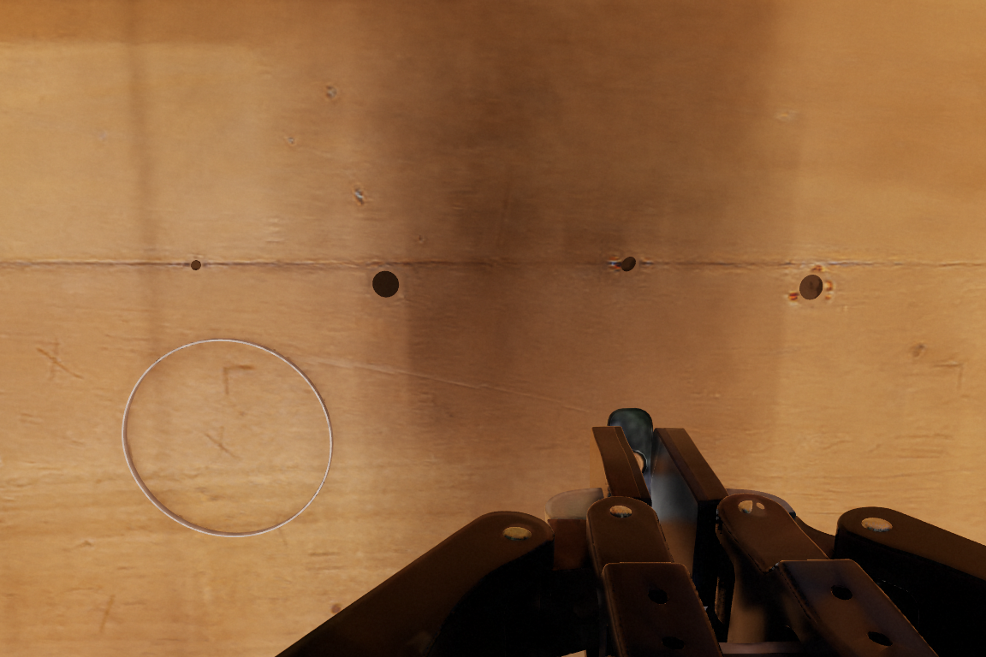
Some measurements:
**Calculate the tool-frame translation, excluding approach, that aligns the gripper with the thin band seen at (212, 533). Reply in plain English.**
To line the gripper up with the thin band seen at (212, 533) in its own frame, it should move 14.1 cm to the left and 7.6 cm down.

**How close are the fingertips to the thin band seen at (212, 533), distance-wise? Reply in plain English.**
The distance separating the thin band seen at (212, 533) from the fingertips is 19.3 cm.

